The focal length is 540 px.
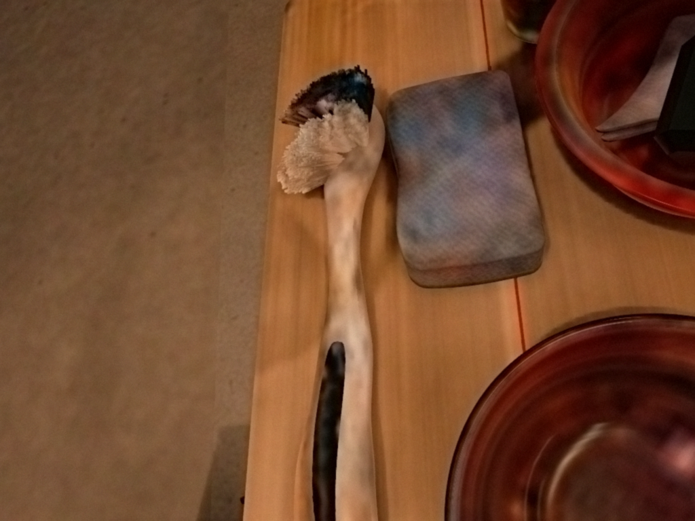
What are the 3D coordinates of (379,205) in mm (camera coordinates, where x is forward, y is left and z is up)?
(313, -18, 32)

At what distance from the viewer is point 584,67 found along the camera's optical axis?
0.873 ft

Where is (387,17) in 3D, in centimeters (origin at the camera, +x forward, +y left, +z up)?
(36.8, -2.8, 16.7)

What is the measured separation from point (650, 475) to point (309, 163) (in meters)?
0.22

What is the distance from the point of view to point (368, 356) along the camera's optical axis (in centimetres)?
26.6

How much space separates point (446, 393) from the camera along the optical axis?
262 mm

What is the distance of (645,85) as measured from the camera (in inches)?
10.45

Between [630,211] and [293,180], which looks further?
[293,180]

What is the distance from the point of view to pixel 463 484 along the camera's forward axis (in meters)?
0.18

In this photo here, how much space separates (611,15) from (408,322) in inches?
7.27

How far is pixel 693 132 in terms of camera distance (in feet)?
0.57

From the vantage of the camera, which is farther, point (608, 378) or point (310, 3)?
point (310, 3)

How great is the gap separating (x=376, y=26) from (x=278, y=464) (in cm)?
28.7

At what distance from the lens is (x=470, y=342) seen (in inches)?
10.59

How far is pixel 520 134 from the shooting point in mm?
275

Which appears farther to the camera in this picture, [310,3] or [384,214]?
[310,3]

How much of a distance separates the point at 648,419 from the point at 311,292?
0.17m
